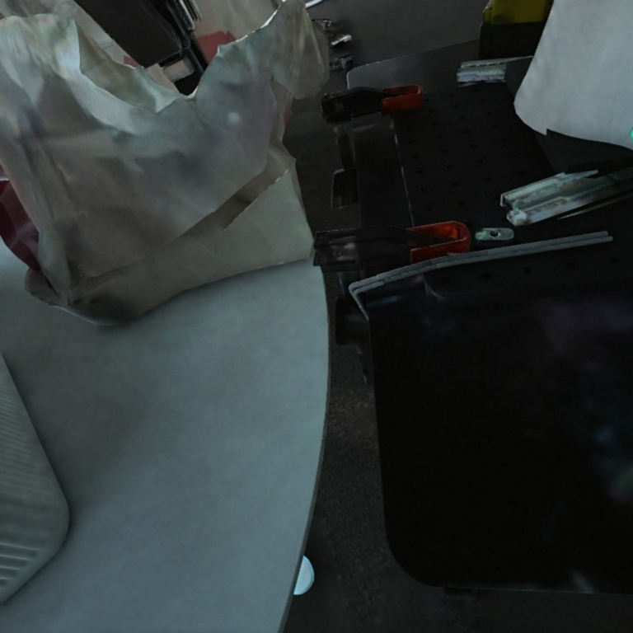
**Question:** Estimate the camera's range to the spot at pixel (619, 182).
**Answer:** 246 mm

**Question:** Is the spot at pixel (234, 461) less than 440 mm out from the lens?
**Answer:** yes

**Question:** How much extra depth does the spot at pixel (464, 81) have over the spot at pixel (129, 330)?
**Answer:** 67 mm

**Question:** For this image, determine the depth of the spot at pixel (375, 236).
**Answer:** 249 mm

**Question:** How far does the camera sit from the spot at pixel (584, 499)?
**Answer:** 178 mm

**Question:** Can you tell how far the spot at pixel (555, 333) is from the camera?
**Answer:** 231 mm

